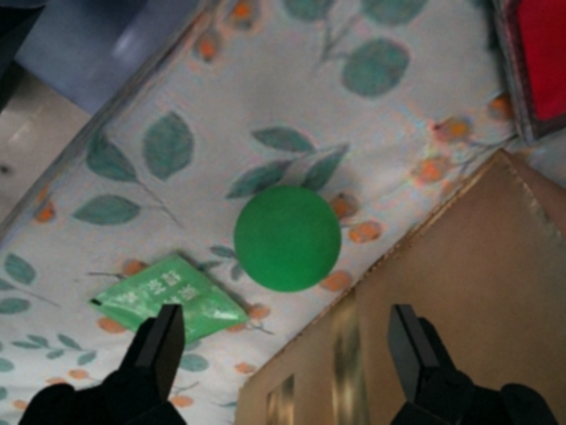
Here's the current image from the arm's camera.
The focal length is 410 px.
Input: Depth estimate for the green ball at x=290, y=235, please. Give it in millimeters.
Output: 213 millimeters
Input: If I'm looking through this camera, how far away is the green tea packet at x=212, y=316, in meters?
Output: 0.335 meters
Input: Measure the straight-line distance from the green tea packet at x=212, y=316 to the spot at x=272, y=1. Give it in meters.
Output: 0.238 meters
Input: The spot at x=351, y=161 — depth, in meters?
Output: 0.244 meters
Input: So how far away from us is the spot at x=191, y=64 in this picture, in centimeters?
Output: 20.4 centimeters
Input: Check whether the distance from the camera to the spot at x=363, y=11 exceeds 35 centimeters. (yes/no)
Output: no
